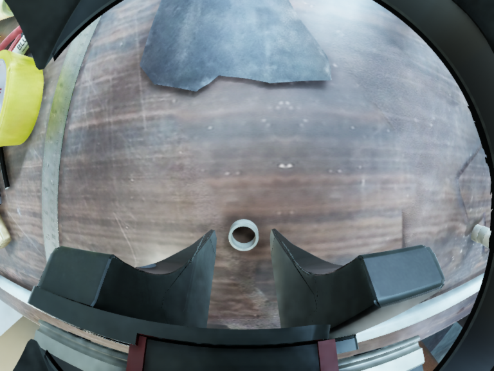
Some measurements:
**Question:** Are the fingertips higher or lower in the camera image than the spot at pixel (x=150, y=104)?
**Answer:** Lower

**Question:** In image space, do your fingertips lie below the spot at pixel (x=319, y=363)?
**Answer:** No

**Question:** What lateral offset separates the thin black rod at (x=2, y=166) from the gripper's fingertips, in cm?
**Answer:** 29.3 cm to the left

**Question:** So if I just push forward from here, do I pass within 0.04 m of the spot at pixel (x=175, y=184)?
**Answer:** No

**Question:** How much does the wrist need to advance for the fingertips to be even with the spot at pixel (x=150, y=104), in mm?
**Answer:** 60 mm

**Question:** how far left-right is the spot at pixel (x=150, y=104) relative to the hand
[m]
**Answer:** 0.068 m to the left

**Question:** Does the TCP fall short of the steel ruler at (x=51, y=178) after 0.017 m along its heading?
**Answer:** Yes

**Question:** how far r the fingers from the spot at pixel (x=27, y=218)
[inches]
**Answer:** 10.1 in

